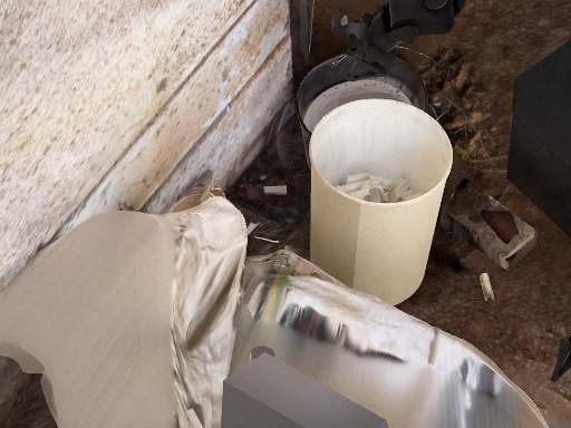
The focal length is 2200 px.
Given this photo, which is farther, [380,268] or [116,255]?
[380,268]

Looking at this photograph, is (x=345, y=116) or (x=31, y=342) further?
(x=345, y=116)

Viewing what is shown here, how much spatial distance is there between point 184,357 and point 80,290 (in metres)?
0.203

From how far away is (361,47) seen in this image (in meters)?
4.000

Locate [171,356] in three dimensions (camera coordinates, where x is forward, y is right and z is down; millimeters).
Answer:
(3561, -185, 231)

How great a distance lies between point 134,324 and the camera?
11.641 ft

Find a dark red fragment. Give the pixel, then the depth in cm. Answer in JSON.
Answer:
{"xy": [506, 227], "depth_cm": 418.1}

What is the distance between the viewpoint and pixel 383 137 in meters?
4.112

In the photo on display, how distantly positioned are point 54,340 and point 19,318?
0.085 m

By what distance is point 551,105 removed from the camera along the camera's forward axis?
4102mm

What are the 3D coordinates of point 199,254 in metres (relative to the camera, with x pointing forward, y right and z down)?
(3.665, -0.144, 0.068)

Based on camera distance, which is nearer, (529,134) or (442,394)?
(442,394)

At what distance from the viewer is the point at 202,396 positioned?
11.888 feet

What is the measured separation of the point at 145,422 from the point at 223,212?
15.93 inches

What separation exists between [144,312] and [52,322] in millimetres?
159

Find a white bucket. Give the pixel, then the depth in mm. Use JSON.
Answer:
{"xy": [393, 272], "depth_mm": 4057}

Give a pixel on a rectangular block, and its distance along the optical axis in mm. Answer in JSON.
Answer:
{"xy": [466, 217], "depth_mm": 4216}

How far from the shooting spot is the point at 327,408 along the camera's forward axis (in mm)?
3356

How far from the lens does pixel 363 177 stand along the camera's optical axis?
13.645 feet

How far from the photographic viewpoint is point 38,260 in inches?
144.30

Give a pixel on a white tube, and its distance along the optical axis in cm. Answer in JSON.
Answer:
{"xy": [366, 184], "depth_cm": 414.9}
